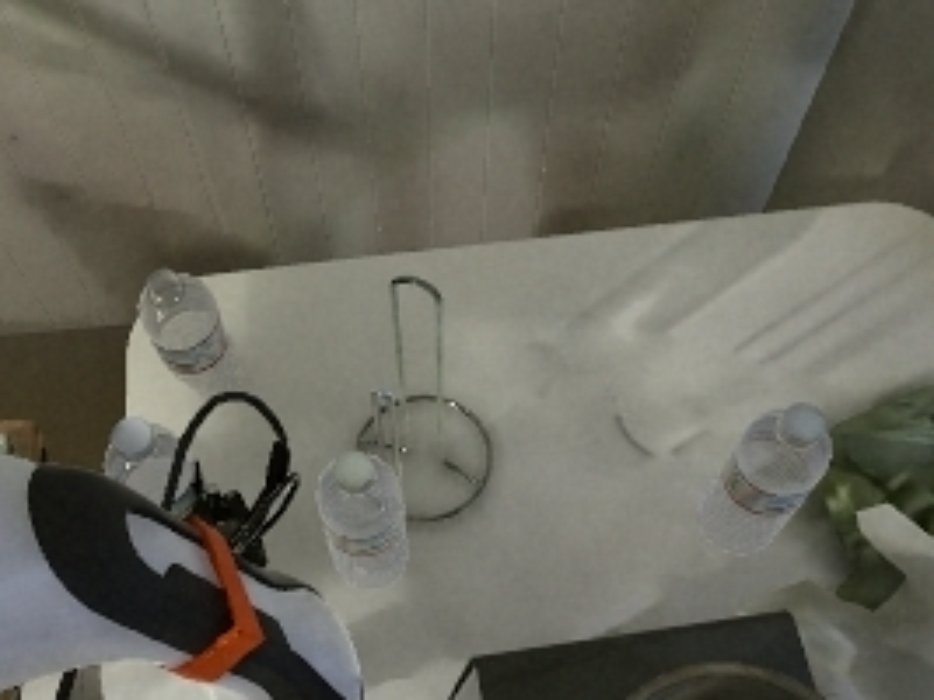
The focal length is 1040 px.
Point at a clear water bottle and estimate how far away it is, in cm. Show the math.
Pixel: (750, 512)
Edge pixels: (728, 455), (797, 508)
Apparent size = sqrt((797 - 728)^2 + (508 - 455)^2) = 87 px
Real size: about 6.4 cm
Distance from the camera = focal length * real size / apparent size = 1040 * 6.4 / 87 = 76.5 cm
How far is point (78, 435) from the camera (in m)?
1.815
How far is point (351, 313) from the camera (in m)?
1.003
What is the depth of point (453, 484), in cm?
92.5
